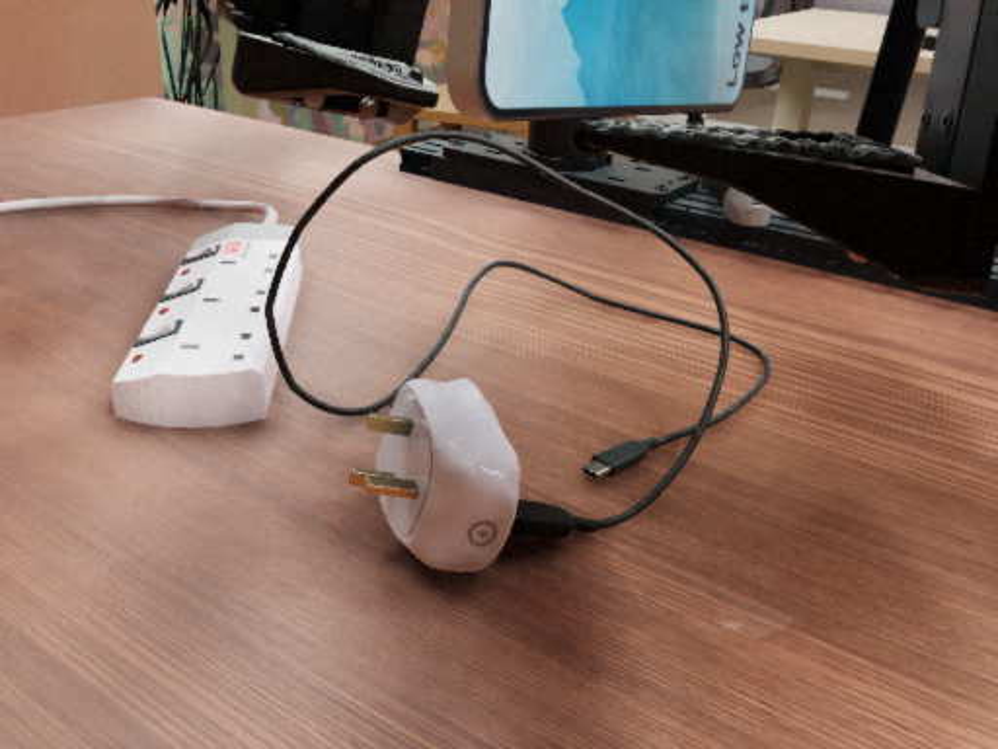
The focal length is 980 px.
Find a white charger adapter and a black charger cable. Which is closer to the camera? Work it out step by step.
White charger adapter: pixel (459, 498), depth ~ 31.4 cm
Black charger cable: pixel (556, 178), depth ~ 42.2 cm
Compare the depths: 31.4 < 42.2
Closer to the camera: white charger adapter
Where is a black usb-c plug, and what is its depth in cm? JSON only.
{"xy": [618, 463], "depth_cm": 39.6}
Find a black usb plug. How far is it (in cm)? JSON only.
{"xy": [535, 515], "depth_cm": 34.5}
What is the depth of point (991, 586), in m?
0.345
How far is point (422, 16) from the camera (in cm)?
36.5
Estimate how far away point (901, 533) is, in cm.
37.2
